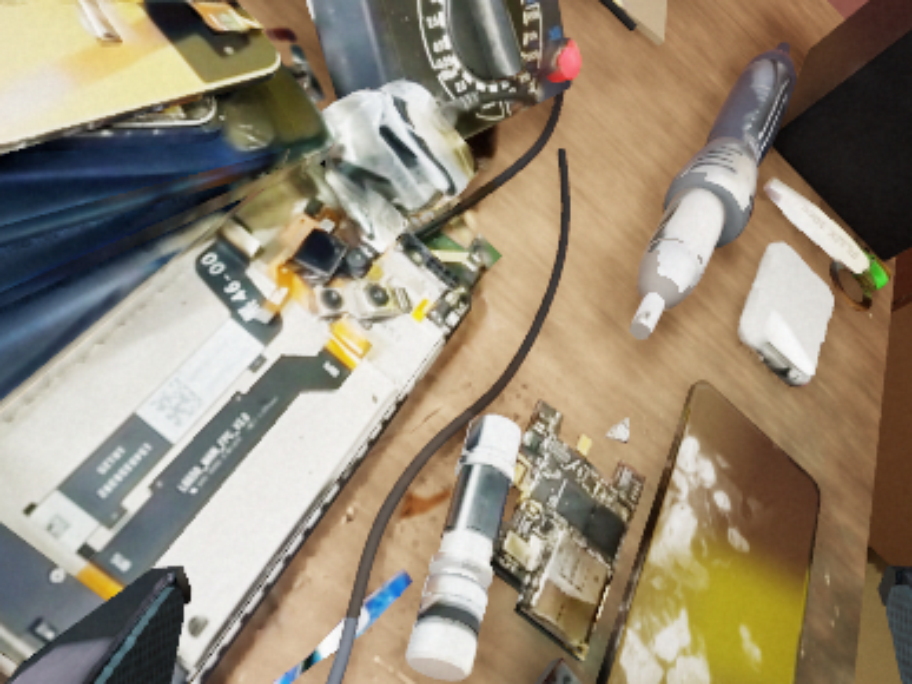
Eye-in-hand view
The left/right displacement of the large black box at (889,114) relative to the tool tip is 18 cm to the right.
The axial distance from the jaws to the spot at (882,362) is 27 cm.
Distance from the fingertips to the dark phone motherboard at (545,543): 16 cm.
Straight-line range from the fingertips to the stained phone screen seen at (696,560): 20 cm.
Moving straight along its axis, the tool tip reaches the level of the large black box after 34 cm.
